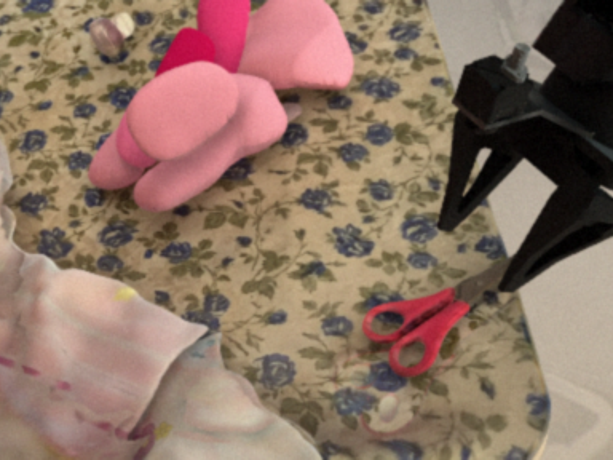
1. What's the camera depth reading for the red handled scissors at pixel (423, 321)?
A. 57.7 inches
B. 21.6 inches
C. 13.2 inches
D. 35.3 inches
B. 21.6 inches
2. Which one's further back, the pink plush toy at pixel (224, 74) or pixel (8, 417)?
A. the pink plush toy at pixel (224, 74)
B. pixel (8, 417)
A. the pink plush toy at pixel (224, 74)
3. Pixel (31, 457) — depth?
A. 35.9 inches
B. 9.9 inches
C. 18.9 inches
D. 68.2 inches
C. 18.9 inches
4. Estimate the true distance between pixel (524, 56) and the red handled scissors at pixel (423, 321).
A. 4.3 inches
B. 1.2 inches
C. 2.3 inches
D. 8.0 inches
D. 8.0 inches
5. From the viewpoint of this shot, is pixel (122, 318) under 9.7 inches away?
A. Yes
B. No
B. No
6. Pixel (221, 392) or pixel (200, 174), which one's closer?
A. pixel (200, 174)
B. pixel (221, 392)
B. pixel (221, 392)
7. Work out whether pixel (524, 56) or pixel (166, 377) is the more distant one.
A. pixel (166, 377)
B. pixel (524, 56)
A. pixel (166, 377)
